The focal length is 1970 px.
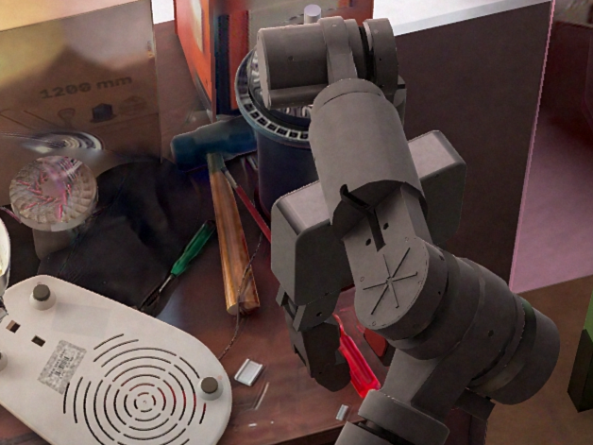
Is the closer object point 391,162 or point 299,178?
point 391,162

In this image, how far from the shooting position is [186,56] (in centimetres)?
224.4

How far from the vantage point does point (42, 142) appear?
6.758 feet

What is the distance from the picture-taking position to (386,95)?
160.5 centimetres

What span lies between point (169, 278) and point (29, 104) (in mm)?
230

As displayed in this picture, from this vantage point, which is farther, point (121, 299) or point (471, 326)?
point (121, 299)

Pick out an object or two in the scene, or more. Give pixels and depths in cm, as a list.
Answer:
- hammer [198, 148]: 212.4 cm
- small rotor [62, 203]: 199.8 cm
- green screwdriver [206, 231]: 208.4 cm
- small rectangular channel [242, 376]: 197.8 cm

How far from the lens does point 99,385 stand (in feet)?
6.412

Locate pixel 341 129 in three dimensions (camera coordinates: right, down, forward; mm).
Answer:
(34, -70, 1480)

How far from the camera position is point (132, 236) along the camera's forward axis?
2.043m

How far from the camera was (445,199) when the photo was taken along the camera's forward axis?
1.775 m

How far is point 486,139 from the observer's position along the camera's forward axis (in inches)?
104.40

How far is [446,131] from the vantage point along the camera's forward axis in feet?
8.570

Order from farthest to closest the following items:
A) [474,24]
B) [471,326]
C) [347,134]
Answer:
[474,24], [347,134], [471,326]

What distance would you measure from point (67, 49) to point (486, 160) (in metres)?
0.875

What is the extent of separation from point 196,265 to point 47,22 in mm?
312

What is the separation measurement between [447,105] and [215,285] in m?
0.626

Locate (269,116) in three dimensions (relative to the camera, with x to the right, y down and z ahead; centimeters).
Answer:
(-2.7, -10.7, 199.3)
